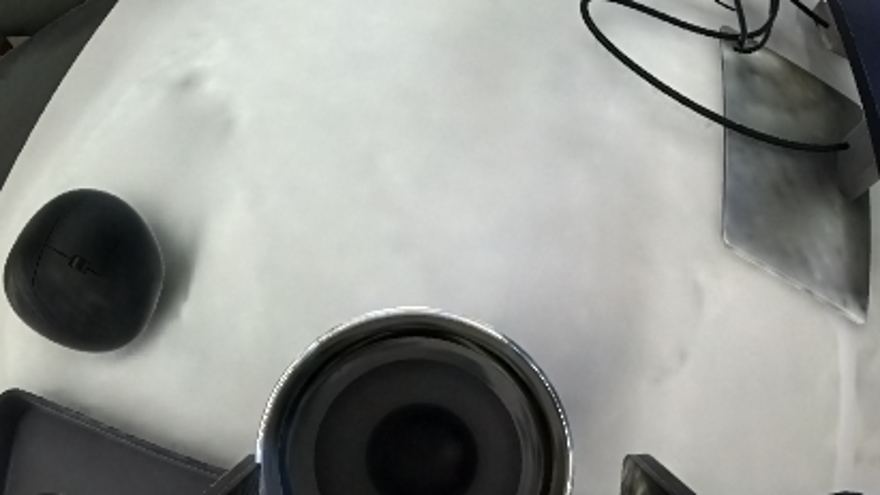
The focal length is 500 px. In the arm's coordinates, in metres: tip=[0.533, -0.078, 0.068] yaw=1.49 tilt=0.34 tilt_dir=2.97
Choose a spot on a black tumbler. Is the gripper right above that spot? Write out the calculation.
Black tumbler: pixel (452, 436)
Going straight down, the gripper lands at: (440, 471)
Offset right in the image ≈ 0.006 m
Offset up in the image ≈ 0.018 m
Image right, in the arm's axes = (cos(yaw), sin(yaw)) = (cos(1.49), sin(1.49)) = (0.081, 0.997)
Image up, in the arm's axes = (-sin(yaw), cos(yaw)) = (-0.997, 0.081)
Move = offset right × image right + offset up × image up = 0.006 × (0.081, 0.997) + 0.018 × (-0.997, 0.081) = (-0.017, 0.007) m
Goal = tip + move = (0.533, -0.078) + (-0.017, 0.007) = (0.516, -0.071) m
Distance to move = √((-0.017)² + 0.007²) = 0.018 m
Lined up (within 0.02 m)? 0.018 < 0.02, so yes
